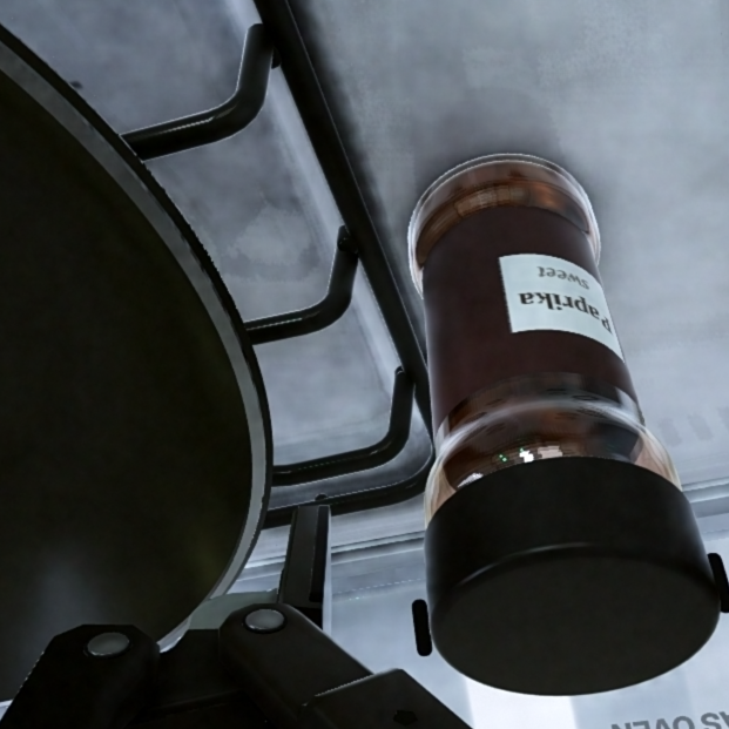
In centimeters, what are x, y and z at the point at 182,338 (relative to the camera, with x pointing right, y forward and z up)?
(-4.0, 20.0, 0.6)

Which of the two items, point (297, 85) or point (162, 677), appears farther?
point (297, 85)

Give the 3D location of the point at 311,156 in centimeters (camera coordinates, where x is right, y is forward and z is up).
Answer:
(-1.4, 24.4, 5.6)

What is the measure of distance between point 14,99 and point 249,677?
11.2cm

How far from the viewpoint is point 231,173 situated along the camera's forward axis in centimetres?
26.0

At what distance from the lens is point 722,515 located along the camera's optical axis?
12.57 inches

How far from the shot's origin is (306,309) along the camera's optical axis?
0.234m

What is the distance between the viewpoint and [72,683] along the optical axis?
0.333 ft

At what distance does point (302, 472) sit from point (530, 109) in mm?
122

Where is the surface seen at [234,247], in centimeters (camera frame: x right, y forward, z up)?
(-4.0, 27.9, 3.6)

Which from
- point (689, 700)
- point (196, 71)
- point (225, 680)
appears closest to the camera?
point (225, 680)

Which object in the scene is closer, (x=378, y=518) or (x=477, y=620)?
(x=477, y=620)

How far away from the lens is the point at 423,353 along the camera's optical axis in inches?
11.06

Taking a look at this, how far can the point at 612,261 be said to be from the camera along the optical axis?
252 millimetres

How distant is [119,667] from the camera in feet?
0.343

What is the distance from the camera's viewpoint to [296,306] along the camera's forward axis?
0.970ft

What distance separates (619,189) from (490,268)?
5.7cm

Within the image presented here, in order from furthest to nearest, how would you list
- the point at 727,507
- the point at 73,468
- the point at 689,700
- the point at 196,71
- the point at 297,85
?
the point at 727,507, the point at 689,700, the point at 73,468, the point at 196,71, the point at 297,85

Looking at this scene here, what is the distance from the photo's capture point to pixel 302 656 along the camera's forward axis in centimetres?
10.8

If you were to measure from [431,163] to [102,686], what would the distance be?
0.162m

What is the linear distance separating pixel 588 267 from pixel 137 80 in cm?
12.8

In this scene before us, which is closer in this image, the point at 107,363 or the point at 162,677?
the point at 162,677

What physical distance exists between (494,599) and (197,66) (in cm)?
16.0
